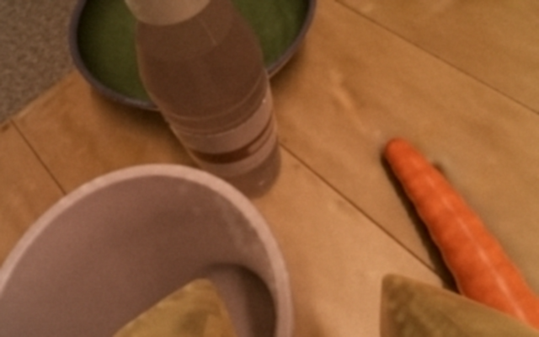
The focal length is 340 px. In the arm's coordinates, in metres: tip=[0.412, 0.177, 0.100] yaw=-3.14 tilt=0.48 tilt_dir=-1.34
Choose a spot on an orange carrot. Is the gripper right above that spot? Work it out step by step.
Orange carrot: pixel (492, 286)
Where the gripper would land: (304, 300)
Gap right in the picture ~ 0.102 m
Gap up in the picture ~ 0.005 m
Picture right, in the arm's axes = (cos(yaw), sin(yaw)) = (cos(-3.14), sin(-3.14)) = (-1.000, -0.002)
Picture up, in the arm's axes = (-sin(yaw), cos(yaw)) = (0.002, -1.000)
Move = gap right * picture right + gap up * picture up = 0.102 * (-1.000, -0.002) + 0.005 * (0.002, -1.000) = (-0.102, -0.005) m
Goal = tip + move = (0.412, 0.177) + (-0.102, -0.005) = (0.310, 0.172) m
Distance to move = sqrt((-0.102)**2 + (-0.005)**2) = 0.102 m
Lined up (within 0.02 m)? 0.102 >= 0.02, so no
